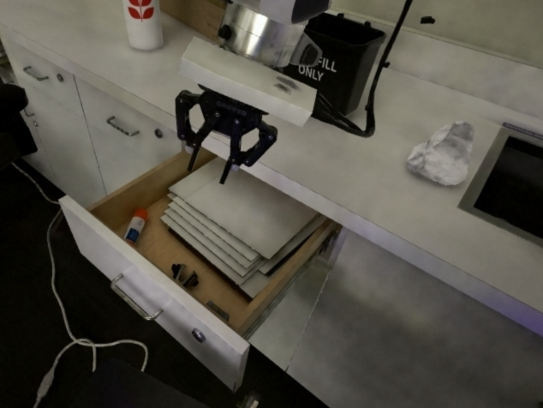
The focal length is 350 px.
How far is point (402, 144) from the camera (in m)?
0.722
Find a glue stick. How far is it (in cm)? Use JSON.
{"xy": [130, 237], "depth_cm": 67.9}
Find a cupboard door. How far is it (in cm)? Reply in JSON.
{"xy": [78, 152], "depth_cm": 126.9}
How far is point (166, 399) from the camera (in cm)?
43.5
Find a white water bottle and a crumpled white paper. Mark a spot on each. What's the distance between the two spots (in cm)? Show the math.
White water bottle: pixel (136, 1), depth ≈ 88.3 cm
Crumpled white paper: pixel (437, 162), depth ≈ 60.4 cm
Offset in the image plane ≈ 74.2 cm
Depth offset = 88.3 - 60.4 = 27.9 cm
Straight-line distance = √(offset in the image plane² + depth offset²) = √(74.2² + 27.9²) = 79.3 cm
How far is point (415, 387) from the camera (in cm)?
75.3
